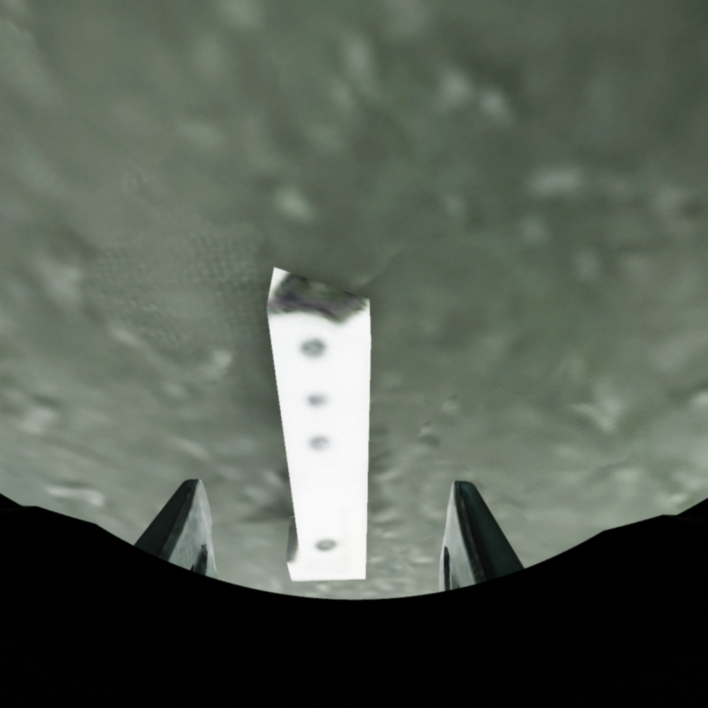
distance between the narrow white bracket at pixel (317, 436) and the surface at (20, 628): 101 millimetres
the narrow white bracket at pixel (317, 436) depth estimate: 117 millimetres
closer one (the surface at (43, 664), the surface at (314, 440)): The surface at (43, 664)
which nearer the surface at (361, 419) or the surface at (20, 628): The surface at (20, 628)
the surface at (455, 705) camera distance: 17 millimetres
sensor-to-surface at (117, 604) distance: 16 millimetres
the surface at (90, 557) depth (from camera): 16 millimetres
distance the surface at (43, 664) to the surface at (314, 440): 104 millimetres
